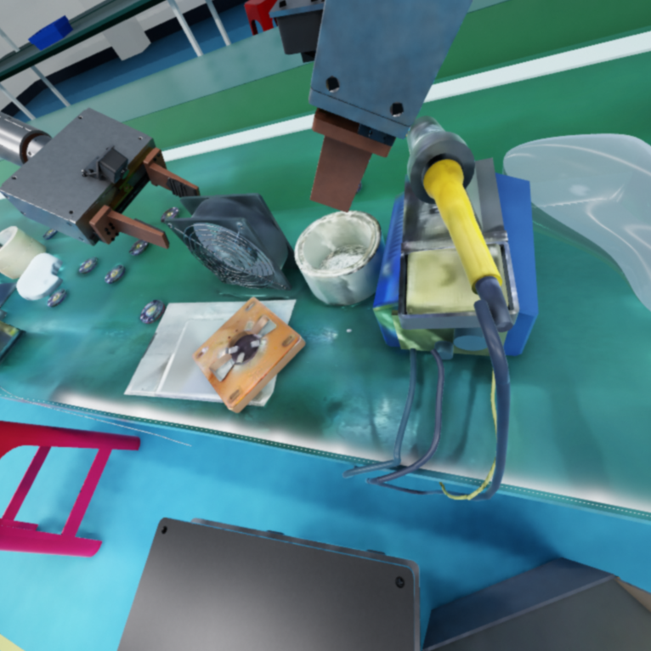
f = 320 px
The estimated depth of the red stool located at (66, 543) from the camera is 94.5 cm.
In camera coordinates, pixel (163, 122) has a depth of 90.2 cm.
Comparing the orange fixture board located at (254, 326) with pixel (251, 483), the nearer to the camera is the orange fixture board located at (254, 326).
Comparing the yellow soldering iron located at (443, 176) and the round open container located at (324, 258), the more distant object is the round open container.
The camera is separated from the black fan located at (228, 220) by 32.4 cm.
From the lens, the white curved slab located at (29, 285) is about 61.9 cm away.
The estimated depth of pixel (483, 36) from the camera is 57.7 cm.
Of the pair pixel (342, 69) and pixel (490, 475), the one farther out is pixel (490, 475).
